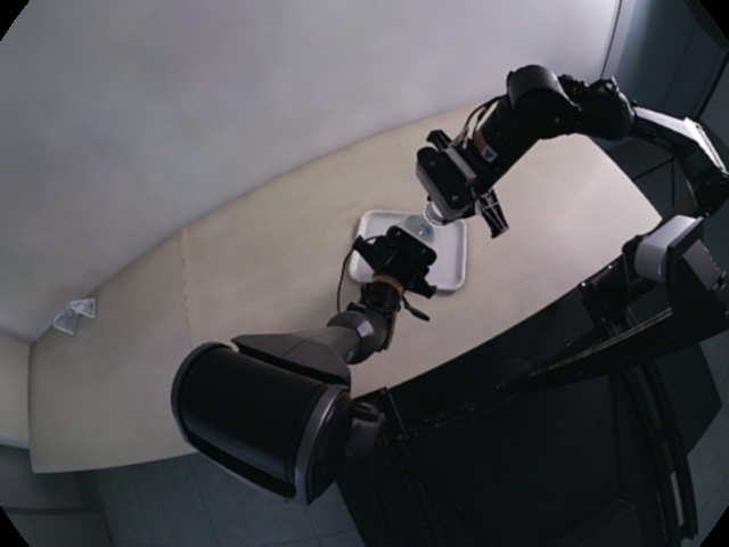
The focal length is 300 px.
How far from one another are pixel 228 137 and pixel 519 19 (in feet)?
3.220

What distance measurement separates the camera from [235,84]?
0.580m

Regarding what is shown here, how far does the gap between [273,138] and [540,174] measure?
2.521 ft

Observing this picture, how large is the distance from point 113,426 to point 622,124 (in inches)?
49.72

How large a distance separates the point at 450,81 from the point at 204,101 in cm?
72.8

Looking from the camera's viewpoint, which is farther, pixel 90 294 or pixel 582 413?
pixel 90 294

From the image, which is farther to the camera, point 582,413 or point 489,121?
point 582,413

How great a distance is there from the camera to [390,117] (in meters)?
0.848

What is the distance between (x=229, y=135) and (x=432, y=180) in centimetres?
65.3

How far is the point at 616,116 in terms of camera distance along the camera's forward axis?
18.0cm

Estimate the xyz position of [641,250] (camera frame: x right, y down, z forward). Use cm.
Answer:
(18.5, -1.6, 13.7)

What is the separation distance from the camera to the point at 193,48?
0.453 metres

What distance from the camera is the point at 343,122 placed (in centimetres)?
80.6

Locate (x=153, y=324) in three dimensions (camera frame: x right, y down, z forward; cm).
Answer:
(-63.1, 15.1, 72.6)

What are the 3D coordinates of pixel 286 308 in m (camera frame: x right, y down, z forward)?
(-0.182, 0.081, 0.677)

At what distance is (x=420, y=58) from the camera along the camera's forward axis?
0.691 metres

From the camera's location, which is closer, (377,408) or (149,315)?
(377,408)

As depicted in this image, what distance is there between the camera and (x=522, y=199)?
0.690 meters

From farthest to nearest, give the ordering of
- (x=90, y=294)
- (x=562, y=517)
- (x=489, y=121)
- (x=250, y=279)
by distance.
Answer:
(x=90, y=294) → (x=250, y=279) → (x=562, y=517) → (x=489, y=121)

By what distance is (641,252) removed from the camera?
137mm

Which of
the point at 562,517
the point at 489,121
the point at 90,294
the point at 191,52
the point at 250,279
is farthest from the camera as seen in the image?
the point at 90,294

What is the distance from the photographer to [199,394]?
13.0 centimetres

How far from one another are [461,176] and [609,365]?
256 mm
